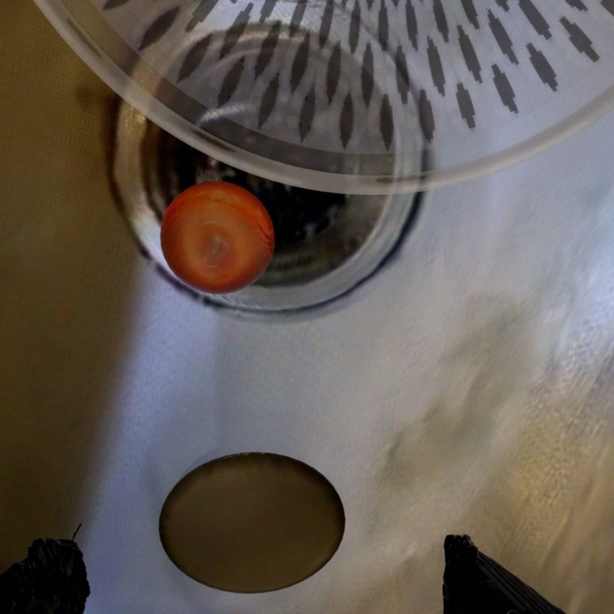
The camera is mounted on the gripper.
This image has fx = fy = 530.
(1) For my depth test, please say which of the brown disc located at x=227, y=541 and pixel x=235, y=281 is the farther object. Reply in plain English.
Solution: Checking the brown disc located at x=227, y=541 against pixel x=235, y=281, the farther from the camera turns out to be the brown disc located at x=227, y=541.
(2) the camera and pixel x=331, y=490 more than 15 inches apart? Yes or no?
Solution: No
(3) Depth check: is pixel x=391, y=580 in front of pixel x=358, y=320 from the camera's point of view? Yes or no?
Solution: No
